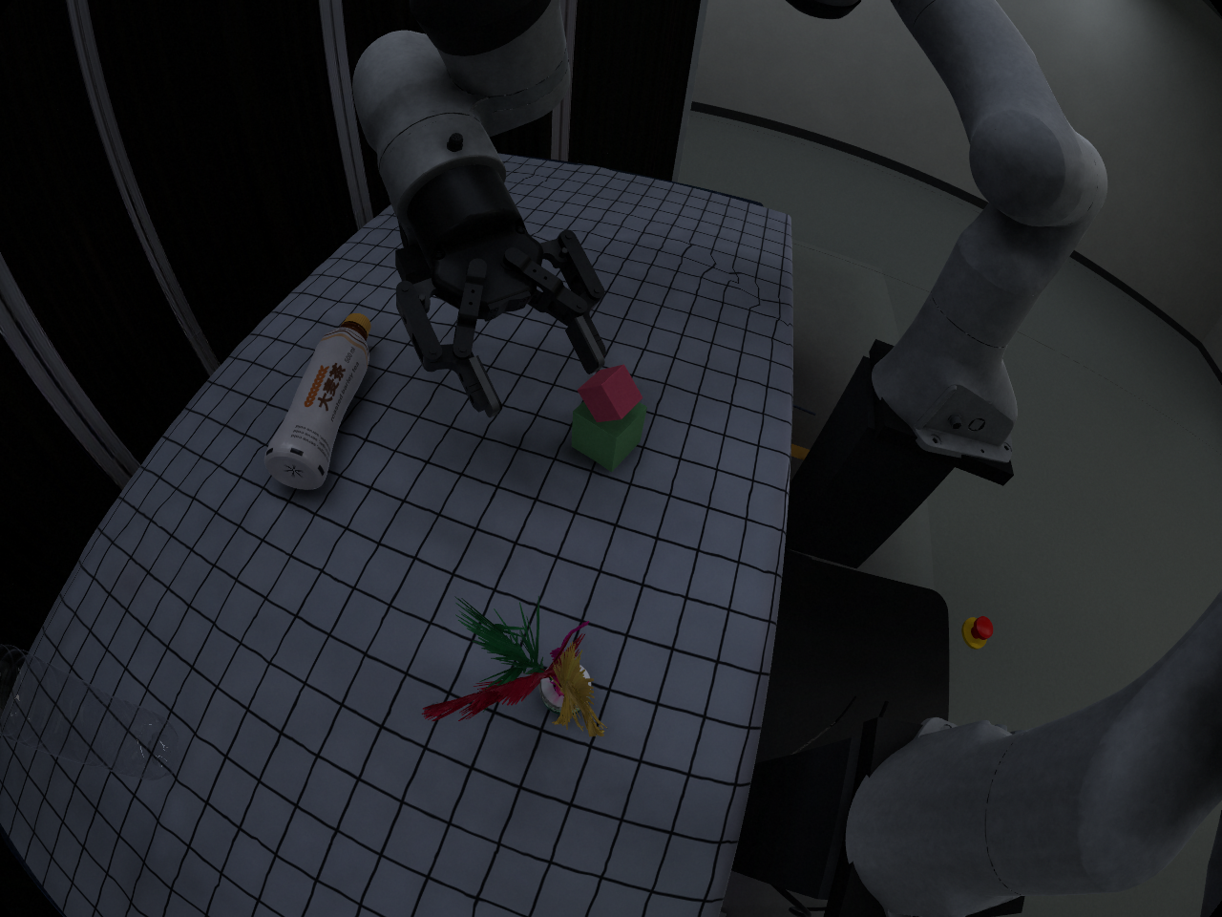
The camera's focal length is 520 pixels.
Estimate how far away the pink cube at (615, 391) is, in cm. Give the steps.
True size ≈ 4.6 cm
Endpoints: (588, 408), (633, 381)
Size in the image = √((633 − 588)² + (408 − 381)²) = 52 px
Distance = focal length × true size ÷ size in the image = 520 × 4.6 ÷ 52 = 46.0 cm
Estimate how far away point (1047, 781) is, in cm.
15.4
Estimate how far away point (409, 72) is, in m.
0.295
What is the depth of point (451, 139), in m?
0.289
